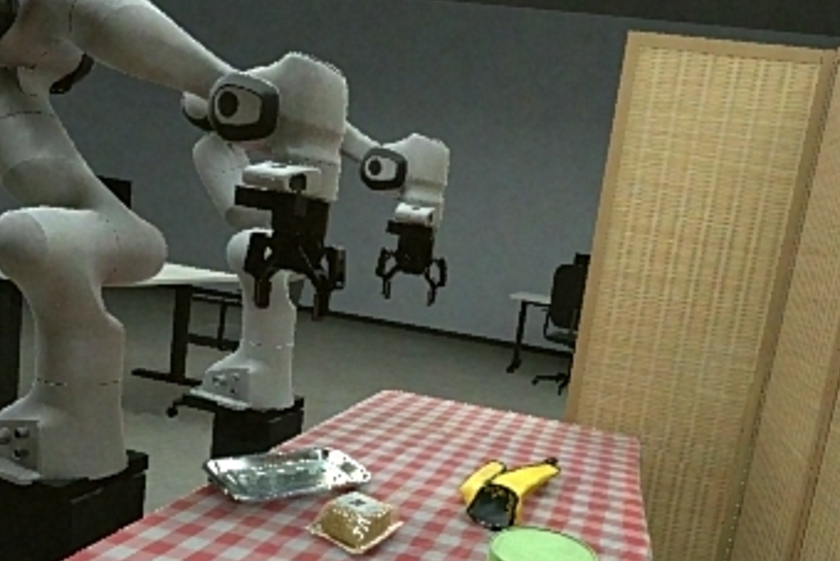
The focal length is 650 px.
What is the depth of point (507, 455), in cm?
142.3
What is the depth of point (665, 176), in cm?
168.9
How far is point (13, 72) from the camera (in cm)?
93.0
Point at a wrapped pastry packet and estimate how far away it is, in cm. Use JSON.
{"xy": [339, 522], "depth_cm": 91.2}
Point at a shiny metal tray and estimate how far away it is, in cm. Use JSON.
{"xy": [315, 463], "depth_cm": 120.2}
